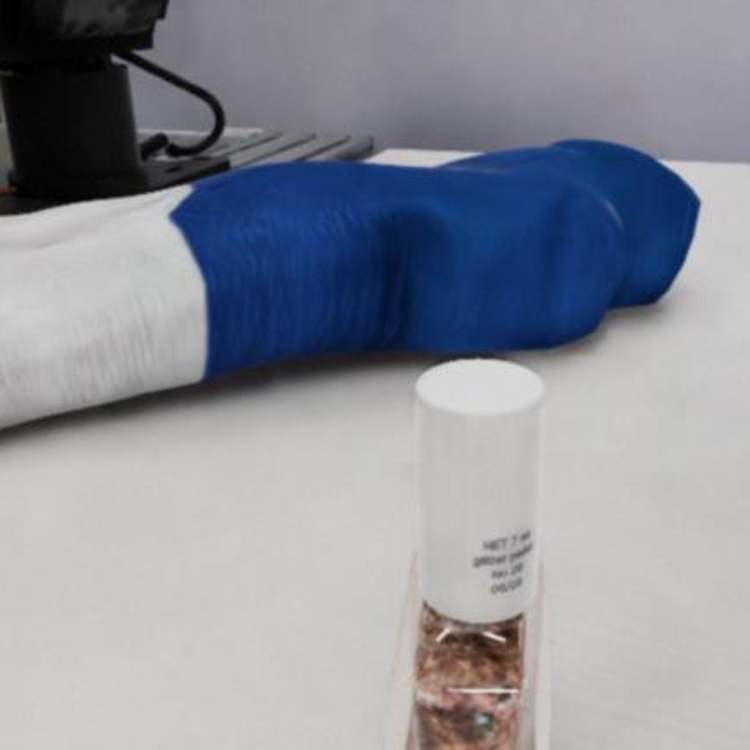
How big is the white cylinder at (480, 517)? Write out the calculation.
Actual size ≈ 3.3 cm
Opposite edges: (480, 359), (480, 623)
Apparent size = 623 - 359 = 264 px
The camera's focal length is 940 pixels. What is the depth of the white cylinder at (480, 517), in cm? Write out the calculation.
Distance = focal length * actual size / apparent size = 940 * 3.3 / 264 = 11.8 cm
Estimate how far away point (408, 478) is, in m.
0.227
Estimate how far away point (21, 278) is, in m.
0.245
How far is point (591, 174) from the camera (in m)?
0.299
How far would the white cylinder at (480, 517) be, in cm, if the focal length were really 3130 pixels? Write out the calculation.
Distance = focal length * actual size / apparent size = 3130 * 3.3 / 264 = 39.1 cm
